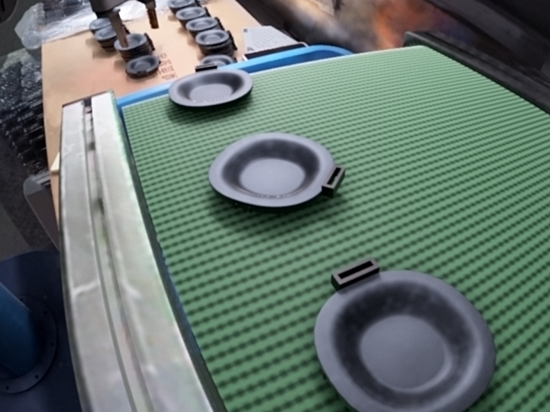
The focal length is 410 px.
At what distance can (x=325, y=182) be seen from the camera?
18.9cm

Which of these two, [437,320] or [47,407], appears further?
[47,407]

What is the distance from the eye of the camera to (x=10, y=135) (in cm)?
97.7

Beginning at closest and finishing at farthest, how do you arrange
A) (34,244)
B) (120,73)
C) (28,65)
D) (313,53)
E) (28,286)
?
(313,53) → (120,73) → (28,286) → (28,65) → (34,244)

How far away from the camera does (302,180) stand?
8.19 inches

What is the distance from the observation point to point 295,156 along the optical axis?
0.722 ft

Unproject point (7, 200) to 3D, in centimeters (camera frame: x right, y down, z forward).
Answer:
(-85.5, -2.0, 111.3)

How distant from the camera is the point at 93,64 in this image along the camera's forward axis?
0.72 m

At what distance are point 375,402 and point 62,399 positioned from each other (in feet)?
2.93

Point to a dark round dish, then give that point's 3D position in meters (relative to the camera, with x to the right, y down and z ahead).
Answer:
[381, 343], at (0.037, 0.049, 0.136)

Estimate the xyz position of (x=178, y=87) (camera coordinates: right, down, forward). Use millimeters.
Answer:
(-73, -86, 288)

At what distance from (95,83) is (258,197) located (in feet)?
2.06

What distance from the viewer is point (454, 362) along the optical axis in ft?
0.41

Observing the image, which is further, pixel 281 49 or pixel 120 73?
pixel 281 49

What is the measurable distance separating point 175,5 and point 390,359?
90.4 centimetres

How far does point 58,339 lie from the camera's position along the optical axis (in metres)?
0.84

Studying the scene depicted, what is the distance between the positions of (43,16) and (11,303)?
70.8 centimetres

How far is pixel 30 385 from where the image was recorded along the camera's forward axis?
75.4 centimetres
